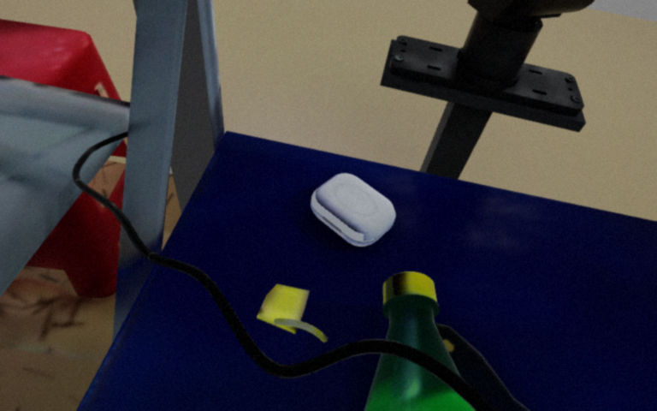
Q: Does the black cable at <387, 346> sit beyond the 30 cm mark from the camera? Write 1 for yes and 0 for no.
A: 0
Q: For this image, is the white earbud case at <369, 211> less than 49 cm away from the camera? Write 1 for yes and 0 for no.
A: 1
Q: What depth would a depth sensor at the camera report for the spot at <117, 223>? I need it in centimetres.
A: approx. 95.6 cm
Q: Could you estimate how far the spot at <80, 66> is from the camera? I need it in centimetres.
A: approx. 77.5 cm
